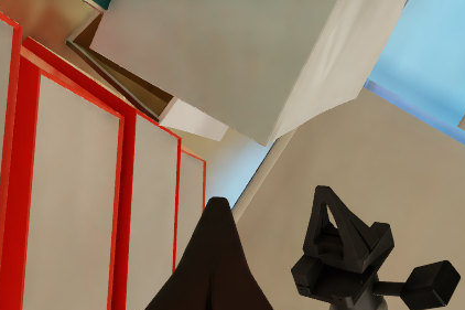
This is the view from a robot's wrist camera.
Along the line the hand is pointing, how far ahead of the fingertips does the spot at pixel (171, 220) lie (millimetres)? Approx. 215 mm
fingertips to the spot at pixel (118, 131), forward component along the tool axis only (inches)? Approx. 8 in
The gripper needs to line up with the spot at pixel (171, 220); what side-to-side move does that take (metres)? Left 0.06 m
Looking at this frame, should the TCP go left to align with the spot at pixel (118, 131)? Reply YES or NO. YES
